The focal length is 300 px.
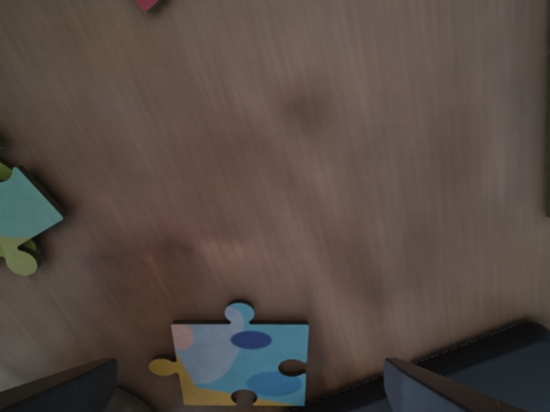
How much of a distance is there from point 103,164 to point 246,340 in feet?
0.296

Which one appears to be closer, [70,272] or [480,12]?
[480,12]

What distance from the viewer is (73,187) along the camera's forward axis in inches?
4.15

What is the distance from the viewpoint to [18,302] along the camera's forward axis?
0.124 m

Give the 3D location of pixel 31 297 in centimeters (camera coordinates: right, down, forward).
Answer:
(-10.1, 3.8, 12.3)

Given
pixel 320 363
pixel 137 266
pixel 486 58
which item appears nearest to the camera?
pixel 486 58

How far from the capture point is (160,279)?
12.0cm

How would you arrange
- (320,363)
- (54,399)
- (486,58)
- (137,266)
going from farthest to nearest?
(320,363) → (137,266) → (486,58) → (54,399)

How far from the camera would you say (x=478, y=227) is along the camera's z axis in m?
0.113

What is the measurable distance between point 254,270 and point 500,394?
12.3 cm

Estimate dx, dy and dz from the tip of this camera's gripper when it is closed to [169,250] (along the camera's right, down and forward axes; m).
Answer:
(-0.033, -0.038, 0.019)

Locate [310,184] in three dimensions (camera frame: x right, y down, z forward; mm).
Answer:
(13, -8, 106)

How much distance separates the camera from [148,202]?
108 millimetres

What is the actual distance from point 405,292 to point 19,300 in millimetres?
160

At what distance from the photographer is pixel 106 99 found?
95 millimetres

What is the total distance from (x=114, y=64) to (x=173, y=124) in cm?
2.4

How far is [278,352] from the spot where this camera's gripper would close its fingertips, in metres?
0.037

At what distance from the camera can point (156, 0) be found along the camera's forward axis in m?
0.082

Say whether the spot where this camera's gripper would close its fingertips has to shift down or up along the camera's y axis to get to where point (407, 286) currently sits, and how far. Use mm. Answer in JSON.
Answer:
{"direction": "up", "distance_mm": 22}

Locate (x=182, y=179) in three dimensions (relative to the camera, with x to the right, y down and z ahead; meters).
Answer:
(-0.032, -0.009, 0.105)

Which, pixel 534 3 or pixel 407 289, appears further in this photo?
pixel 407 289

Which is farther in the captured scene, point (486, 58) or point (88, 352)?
point (88, 352)

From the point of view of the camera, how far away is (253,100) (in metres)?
0.095

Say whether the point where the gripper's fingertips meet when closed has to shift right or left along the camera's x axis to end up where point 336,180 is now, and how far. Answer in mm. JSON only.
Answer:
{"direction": "right", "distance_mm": 30}

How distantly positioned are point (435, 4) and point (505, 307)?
122mm

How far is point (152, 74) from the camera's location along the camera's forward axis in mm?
92

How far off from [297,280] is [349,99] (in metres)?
0.071
